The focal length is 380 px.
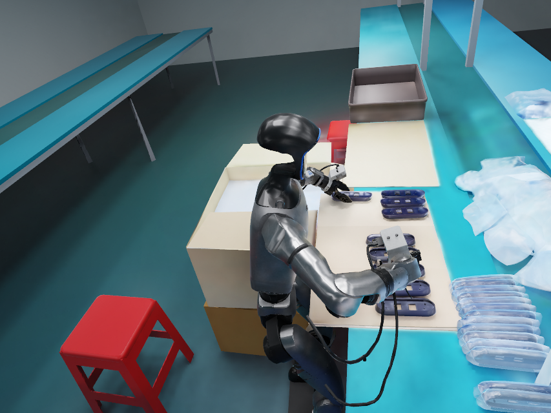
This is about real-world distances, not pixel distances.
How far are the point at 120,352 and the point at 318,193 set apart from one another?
1.044 m

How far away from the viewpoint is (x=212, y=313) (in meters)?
1.676

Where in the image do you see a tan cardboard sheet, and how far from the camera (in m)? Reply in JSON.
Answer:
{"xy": [376, 156], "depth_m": 1.690}

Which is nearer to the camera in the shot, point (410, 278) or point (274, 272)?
point (410, 278)

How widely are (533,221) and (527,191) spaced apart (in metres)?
0.113

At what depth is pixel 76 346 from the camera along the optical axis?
143.8 centimetres

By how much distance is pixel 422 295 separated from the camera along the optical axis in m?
1.030

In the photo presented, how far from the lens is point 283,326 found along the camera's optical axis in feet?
3.555

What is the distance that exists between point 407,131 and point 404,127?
0.046 m

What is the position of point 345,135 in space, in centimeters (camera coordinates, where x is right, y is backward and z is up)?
(47.0, -251.9, 47.2)

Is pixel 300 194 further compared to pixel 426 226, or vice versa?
pixel 426 226

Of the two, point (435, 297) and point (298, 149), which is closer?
point (298, 149)

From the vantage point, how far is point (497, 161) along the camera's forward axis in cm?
148.8

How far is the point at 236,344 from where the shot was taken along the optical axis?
1.793m

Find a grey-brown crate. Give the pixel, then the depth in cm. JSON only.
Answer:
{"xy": [391, 99], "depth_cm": 218.6}

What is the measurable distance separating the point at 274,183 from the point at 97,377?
1376mm

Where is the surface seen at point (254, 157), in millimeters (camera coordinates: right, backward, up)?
(-106, -1938, 254)

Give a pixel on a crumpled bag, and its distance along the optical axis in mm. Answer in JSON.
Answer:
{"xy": [487, 163], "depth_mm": 1500}

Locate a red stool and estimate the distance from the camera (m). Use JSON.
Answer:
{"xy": [120, 344], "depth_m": 1.416}

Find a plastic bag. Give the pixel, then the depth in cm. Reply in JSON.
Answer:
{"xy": [503, 246], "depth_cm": 113.0}

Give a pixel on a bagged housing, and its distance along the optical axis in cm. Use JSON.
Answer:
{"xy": [526, 346], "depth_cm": 83.1}

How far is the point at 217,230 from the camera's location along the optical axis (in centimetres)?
148.8

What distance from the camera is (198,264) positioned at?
4.882 feet
